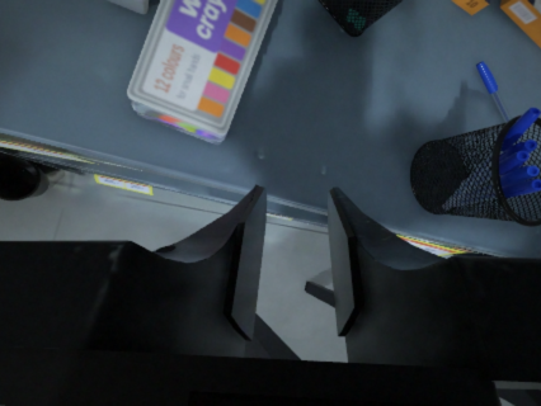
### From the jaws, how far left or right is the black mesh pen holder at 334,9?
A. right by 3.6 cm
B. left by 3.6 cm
A

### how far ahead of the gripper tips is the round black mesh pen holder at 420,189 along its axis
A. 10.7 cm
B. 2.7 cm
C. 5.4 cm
A

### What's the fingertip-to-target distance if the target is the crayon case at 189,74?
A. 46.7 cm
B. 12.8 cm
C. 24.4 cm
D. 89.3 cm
B

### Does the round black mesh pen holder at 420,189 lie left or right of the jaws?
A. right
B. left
A

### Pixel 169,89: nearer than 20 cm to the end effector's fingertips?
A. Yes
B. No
A

